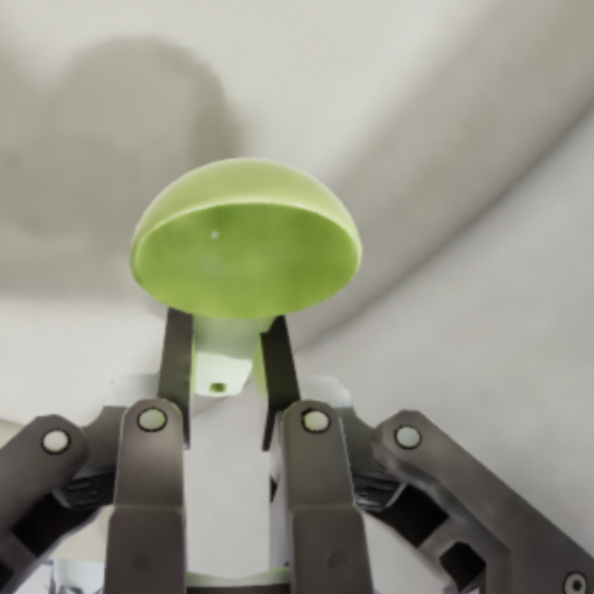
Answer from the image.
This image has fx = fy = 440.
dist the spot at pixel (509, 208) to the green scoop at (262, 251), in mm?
About 95 millimetres
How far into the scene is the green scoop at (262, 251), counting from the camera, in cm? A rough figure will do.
About 10 centimetres
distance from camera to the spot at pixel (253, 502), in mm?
About 208 millimetres
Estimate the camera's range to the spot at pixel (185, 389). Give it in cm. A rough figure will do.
About 9 centimetres
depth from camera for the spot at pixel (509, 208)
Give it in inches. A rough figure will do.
About 6 inches
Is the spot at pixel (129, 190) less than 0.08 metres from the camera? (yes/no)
No
